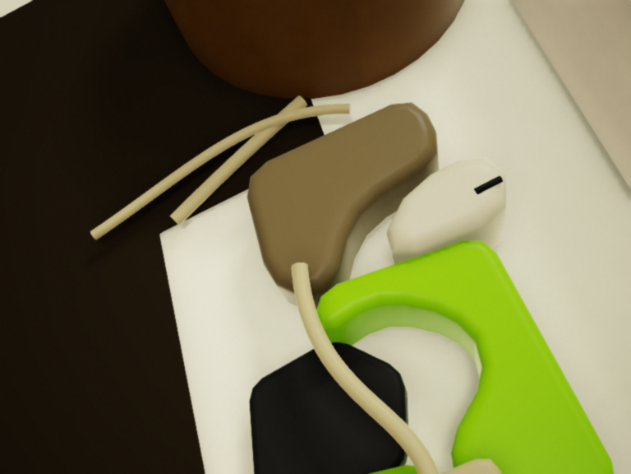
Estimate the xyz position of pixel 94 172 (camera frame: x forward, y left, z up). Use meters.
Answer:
(0.226, 0.069, 0.020)

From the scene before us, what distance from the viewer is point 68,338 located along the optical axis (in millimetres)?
204

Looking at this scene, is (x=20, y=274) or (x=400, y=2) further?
(x=20, y=274)

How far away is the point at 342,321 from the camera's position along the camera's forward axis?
170mm

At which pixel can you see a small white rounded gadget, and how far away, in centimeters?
(452,207), 16.9 centimeters

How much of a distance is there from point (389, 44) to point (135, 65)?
88mm

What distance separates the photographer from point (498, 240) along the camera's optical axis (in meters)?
0.186

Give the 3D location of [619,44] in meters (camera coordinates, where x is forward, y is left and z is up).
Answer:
(0.167, -0.070, 0.044)

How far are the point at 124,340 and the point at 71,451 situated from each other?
0.032m

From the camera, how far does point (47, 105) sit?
24.2cm

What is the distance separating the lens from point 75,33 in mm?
253

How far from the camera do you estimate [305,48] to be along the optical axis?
7.90 inches

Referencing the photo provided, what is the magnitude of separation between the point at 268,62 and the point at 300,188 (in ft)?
0.144

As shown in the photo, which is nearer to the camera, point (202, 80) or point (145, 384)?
point (145, 384)

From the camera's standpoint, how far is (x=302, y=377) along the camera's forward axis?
177mm

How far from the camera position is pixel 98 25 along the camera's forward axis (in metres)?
0.252

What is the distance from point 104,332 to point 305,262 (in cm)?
6.4

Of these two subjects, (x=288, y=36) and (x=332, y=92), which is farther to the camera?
(x=332, y=92)
